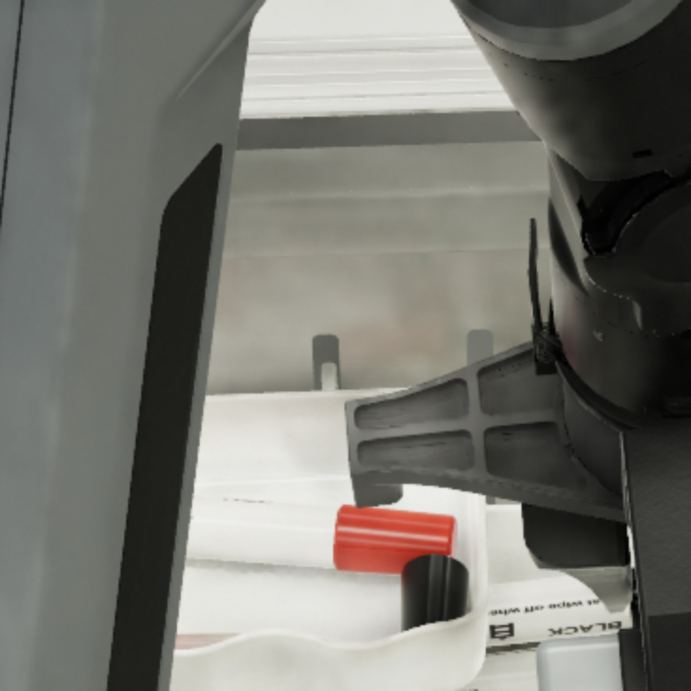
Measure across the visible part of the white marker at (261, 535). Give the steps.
Actual span ~ 1.6 cm
Edge pixels: (260, 562), (264, 501)
Span in pixels = sqrt((264 - 260)**2 + (562 - 501)**2) = 61 px
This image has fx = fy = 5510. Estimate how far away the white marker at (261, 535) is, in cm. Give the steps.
Depth = focal length * actual span / span in pixels = 5510 * 1.6 / 61 = 144.5 cm
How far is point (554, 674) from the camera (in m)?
1.252
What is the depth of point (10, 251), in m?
0.928
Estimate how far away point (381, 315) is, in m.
1.412
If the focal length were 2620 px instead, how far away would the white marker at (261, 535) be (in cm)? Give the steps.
Depth = focal length * actual span / span in pixels = 2620 * 1.6 / 61 = 68.7 cm
